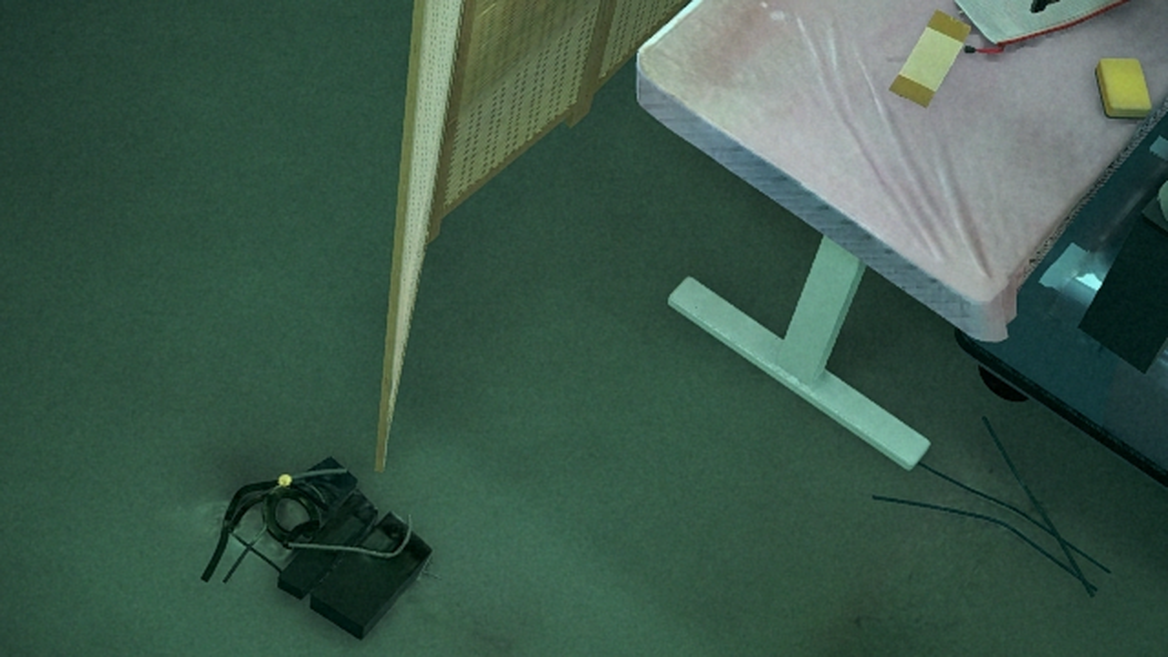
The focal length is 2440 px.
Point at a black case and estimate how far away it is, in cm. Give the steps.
Position in the image: (385, 579)
Endpoints: (346, 556), (395, 600)
Size in pixels = sqrt((395 - 346)^2 + (600 - 556)^2) = 66 px
Physical size: about 11.2 cm
Depth = focal length * physical size / size in pixels = 2440 * 11.2 / 66 = 414.1 cm
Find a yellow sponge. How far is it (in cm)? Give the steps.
Position in the image: (1119, 92)
Endpoints: (1100, 94), (1145, 84)
Size in pixels = sqrt((1145 - 1100)^2 + (94 - 84)^2) = 46 px
Physical size: about 8.0 cm
Depth = focal length * physical size / size in pixels = 2440 * 8.0 / 46 = 424.3 cm
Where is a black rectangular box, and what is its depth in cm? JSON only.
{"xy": [362, 511], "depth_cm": 423.2}
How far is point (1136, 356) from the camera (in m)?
4.185
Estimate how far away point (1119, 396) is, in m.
4.313
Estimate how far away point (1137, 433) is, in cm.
434.5
